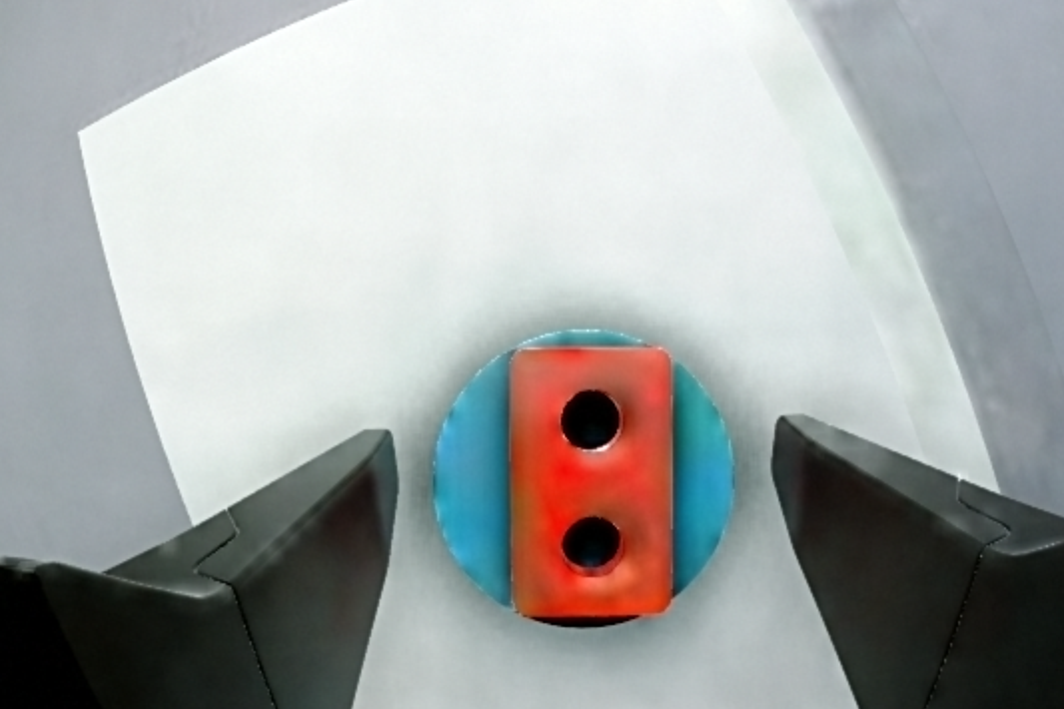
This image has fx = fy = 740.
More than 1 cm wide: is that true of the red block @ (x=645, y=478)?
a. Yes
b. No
a
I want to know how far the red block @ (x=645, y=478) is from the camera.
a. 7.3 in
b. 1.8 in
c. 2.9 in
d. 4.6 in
d
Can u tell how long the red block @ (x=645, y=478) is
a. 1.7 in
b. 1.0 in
a
